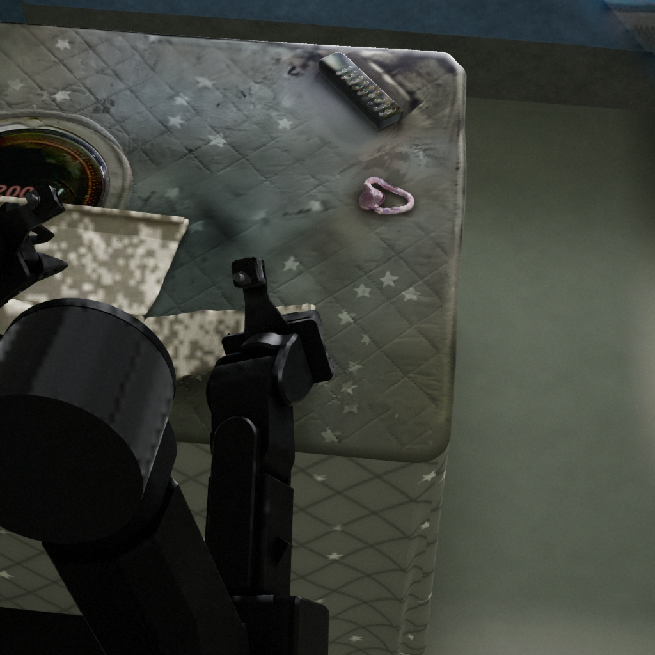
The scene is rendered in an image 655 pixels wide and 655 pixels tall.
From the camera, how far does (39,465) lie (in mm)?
644

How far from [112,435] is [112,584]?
0.417 ft

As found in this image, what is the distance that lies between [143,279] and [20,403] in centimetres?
69.3

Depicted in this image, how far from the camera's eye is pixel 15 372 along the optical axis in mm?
632

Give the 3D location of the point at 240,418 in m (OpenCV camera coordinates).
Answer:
(-0.076, 0.079, 0.943)

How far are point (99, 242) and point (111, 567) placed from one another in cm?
71.4

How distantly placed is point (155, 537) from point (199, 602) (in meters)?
0.079

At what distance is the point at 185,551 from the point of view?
732 mm

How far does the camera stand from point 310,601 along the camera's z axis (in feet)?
2.942

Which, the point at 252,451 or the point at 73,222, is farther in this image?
the point at 73,222

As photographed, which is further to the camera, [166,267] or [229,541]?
[166,267]

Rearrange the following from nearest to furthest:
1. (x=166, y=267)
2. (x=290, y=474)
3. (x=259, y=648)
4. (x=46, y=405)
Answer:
(x=46, y=405)
(x=259, y=648)
(x=290, y=474)
(x=166, y=267)

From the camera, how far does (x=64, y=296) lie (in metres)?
1.282

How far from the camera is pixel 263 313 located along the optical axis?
1050 mm

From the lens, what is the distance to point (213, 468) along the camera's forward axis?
93.6 cm

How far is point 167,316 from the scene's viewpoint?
4.107 feet

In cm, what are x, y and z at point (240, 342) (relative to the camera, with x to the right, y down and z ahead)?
(-8.6, 1.5, 107.1)
